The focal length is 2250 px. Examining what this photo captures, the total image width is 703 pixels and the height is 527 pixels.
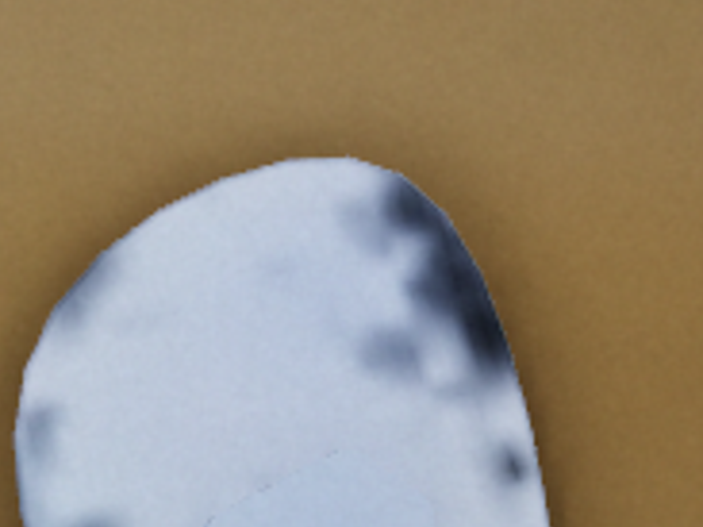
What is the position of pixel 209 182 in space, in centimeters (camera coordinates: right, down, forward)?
(-1.4, -0.8, 21.9)

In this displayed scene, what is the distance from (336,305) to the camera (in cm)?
21.1

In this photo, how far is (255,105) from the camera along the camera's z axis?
0.221 m

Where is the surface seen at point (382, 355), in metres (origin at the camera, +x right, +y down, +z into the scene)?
(0.003, 0.009, 0.211)

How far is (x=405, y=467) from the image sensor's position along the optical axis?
0.209 m

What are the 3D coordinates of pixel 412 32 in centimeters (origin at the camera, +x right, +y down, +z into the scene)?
(0.6, -2.3, 22.4)

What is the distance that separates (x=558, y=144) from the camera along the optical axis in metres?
0.223

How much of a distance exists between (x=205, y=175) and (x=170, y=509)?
0.034 m

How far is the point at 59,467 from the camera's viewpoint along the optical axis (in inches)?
8.11

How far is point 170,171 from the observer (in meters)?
0.219

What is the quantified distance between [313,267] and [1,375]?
3.2 cm

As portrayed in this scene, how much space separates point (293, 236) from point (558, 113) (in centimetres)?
3.1

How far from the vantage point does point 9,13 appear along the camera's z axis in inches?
8.68

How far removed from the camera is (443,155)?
221mm

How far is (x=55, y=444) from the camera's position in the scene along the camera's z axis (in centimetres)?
20.6
